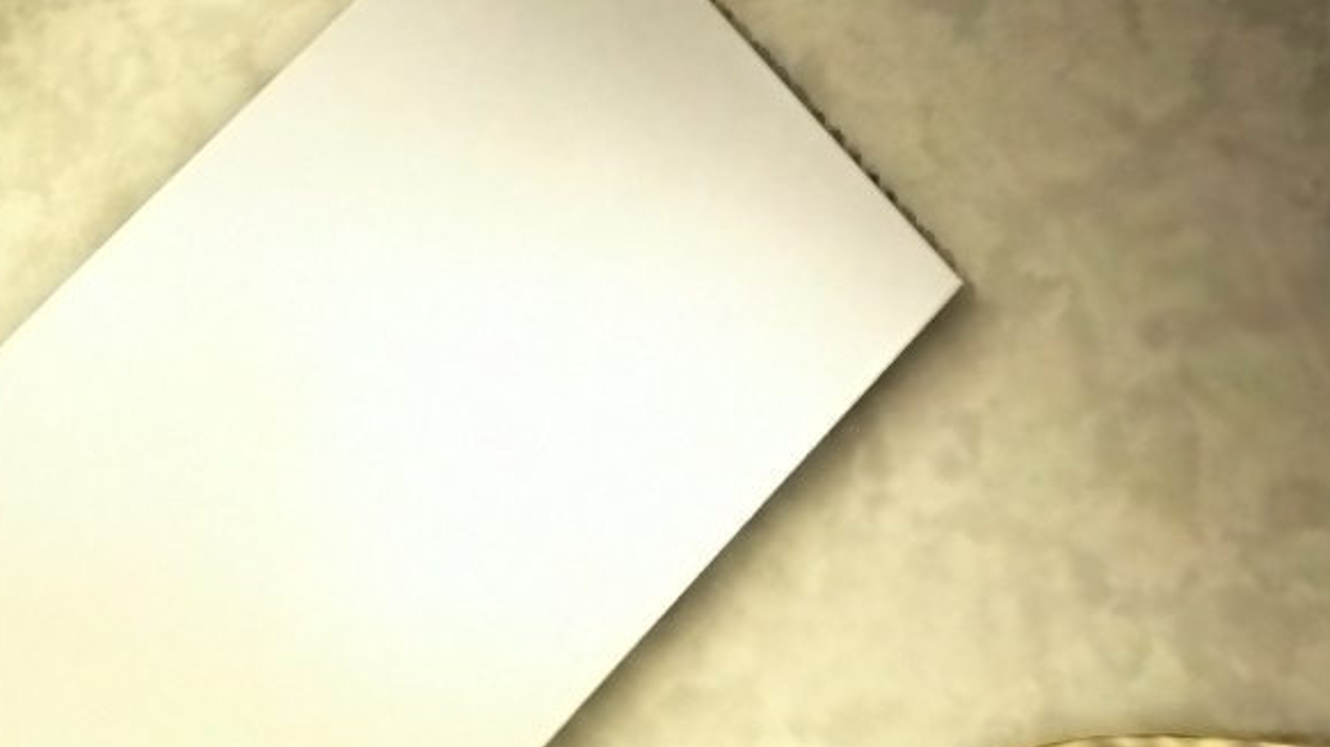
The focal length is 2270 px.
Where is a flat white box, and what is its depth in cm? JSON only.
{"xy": [414, 300], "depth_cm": 29.2}
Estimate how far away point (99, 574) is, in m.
0.288
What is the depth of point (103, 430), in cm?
28.9
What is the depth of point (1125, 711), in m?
0.311
